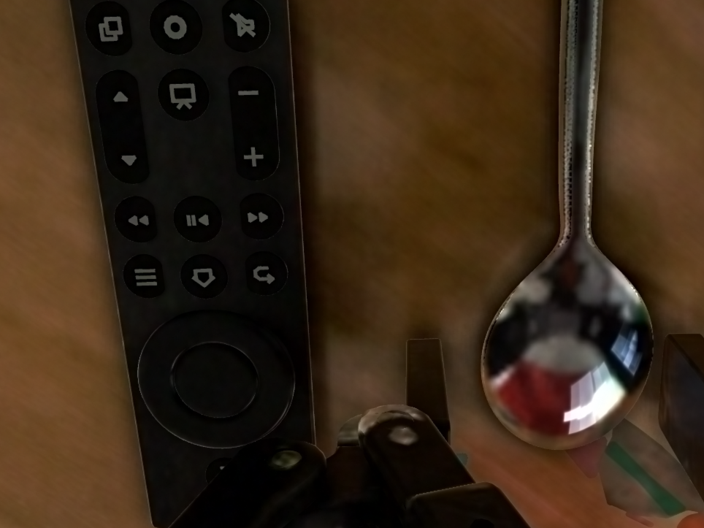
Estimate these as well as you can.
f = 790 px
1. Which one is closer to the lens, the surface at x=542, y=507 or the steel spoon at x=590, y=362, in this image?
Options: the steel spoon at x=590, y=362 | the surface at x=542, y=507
the steel spoon at x=590, y=362
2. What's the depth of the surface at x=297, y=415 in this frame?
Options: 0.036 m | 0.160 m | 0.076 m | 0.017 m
0.160 m
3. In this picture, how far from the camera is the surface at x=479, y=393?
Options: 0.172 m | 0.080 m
0.172 m
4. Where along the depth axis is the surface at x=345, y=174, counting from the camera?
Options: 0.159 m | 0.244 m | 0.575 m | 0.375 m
0.159 m
